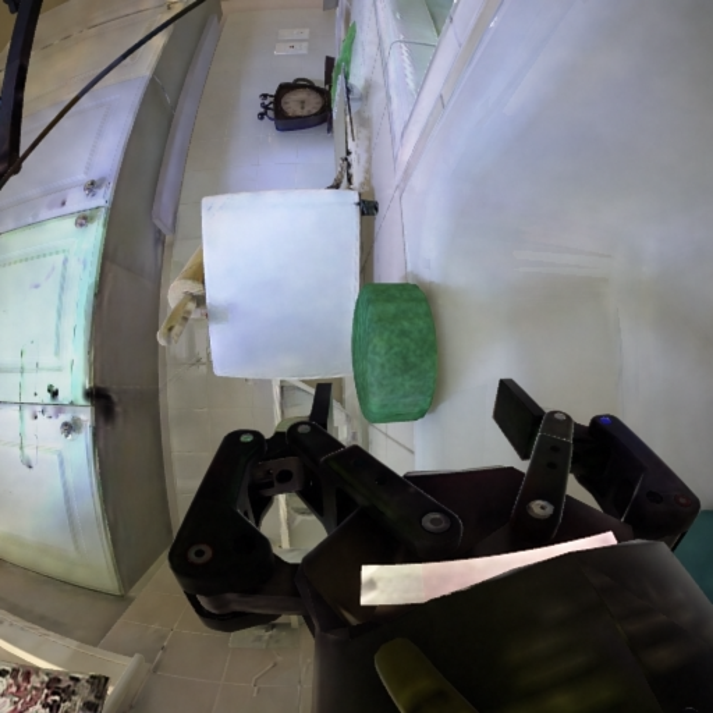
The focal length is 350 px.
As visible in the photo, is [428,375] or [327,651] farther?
[428,375]

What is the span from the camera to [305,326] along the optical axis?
0.414 metres

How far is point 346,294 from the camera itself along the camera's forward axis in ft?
1.333

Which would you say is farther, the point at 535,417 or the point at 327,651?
the point at 535,417

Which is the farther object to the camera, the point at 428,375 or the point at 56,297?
the point at 56,297

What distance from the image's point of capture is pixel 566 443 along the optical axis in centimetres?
9.1

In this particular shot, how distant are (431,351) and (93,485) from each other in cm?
62.9

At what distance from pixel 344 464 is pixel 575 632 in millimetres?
70

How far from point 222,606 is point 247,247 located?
1.224 ft

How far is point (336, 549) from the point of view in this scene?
0.227 ft

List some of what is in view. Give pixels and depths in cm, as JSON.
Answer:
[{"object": "black clock", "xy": [287, 103], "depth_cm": 82.8}, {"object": "green scouring sponge", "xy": [403, 392], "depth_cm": 20.3}, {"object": "white box", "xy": [266, 259], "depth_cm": 38.3}]

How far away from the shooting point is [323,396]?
0.142 m

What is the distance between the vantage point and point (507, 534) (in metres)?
0.069

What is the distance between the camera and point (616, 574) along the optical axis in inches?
1.18

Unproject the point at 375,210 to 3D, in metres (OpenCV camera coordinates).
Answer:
(0.021, -0.160, 0.366)

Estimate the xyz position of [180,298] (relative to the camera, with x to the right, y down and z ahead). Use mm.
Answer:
(-224, -73, 409)

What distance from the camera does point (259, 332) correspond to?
41.1cm

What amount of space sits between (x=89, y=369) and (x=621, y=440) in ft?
2.266
